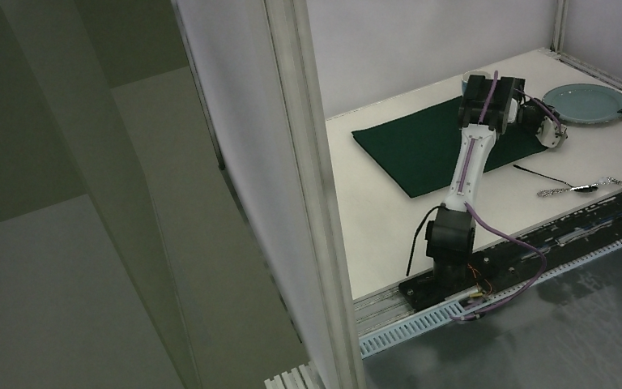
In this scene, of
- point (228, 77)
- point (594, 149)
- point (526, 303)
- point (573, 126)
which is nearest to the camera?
point (228, 77)

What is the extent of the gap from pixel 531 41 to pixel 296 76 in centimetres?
168.3

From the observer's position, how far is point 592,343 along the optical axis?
0.978 m

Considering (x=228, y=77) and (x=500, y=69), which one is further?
(x=500, y=69)

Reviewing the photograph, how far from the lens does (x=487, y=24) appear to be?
5.924 feet

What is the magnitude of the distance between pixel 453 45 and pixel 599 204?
2.524 feet

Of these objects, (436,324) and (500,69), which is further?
(500,69)

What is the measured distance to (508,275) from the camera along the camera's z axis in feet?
3.702

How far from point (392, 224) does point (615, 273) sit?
1.530 ft

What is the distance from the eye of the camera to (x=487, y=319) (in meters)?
1.051

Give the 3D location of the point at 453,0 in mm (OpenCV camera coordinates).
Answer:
(437, -596, 1711)

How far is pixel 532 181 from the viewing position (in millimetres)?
1351

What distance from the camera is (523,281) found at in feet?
3.639

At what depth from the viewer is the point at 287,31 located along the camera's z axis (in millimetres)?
440

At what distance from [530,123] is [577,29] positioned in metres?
0.601

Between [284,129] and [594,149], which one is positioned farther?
[594,149]

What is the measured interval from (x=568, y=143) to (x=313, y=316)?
967 millimetres

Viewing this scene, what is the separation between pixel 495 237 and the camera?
1.222 meters

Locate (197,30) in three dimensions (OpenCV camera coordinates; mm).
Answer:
(-227, -327, 1110)

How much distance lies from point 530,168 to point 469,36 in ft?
1.992

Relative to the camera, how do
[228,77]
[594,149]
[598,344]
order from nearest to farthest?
1. [228,77]
2. [598,344]
3. [594,149]

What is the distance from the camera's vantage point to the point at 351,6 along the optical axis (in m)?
1.601

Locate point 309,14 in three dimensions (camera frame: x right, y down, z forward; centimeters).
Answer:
(-0.3, -50.7, 156.7)
